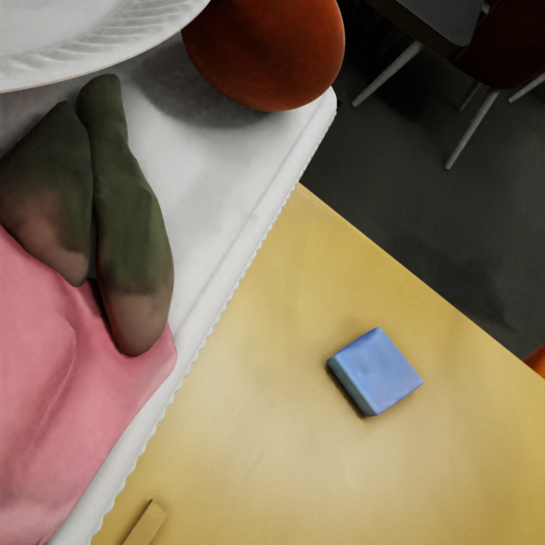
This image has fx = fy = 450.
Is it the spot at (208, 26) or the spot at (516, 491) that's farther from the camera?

The spot at (516, 491)

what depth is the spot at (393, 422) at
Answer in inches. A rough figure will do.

About 15 in

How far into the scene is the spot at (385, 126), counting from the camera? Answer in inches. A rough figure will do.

About 73 in

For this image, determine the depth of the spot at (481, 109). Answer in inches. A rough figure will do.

About 66 in

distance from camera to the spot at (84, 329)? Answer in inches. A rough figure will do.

About 6 in

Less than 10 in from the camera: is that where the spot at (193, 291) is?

Yep

